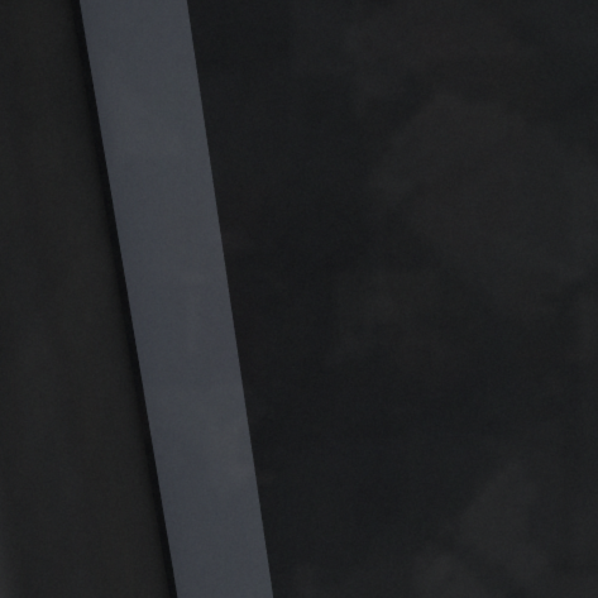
> Which is the more distant of the surface at (20, 451) and the surface at (191, 462)?
The surface at (191, 462)
> i need the depth for the surface at (513, 400)
(Unit: cm)
41.2 cm
> Camera-to-surface at (226, 460) range? (Unit: cm)
41.5 cm
> Camera distance of the surface at (206, 335)? (Unit: cm)
40.5 cm
> I want to know how far the surface at (234, 511) is from the camera. (Unit: cm)
41.9 cm
